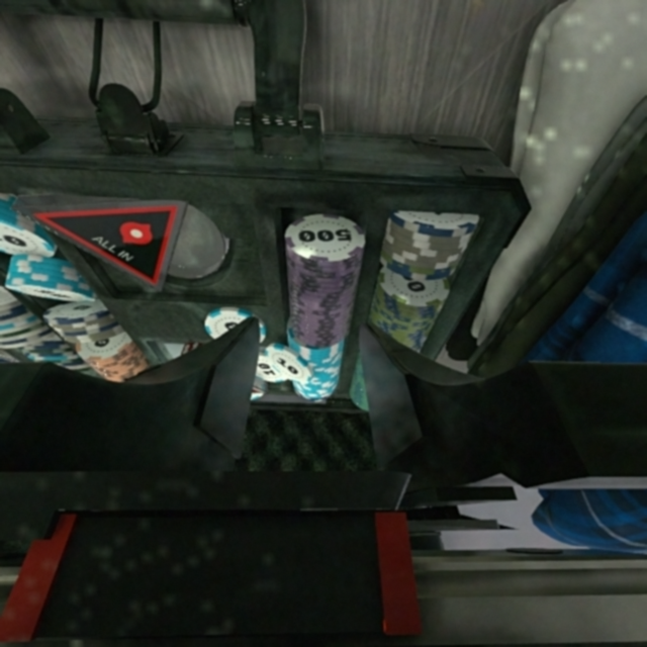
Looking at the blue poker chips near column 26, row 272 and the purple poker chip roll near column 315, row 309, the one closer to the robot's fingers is the purple poker chip roll.
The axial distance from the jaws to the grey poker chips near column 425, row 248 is 13 millimetres.
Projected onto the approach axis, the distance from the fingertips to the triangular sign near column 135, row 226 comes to 34 millimetres.
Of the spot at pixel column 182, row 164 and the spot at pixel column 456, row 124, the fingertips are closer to the spot at pixel column 182, row 164.
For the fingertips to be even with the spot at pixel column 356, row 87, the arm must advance 87 millimetres.
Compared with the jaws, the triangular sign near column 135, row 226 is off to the left.
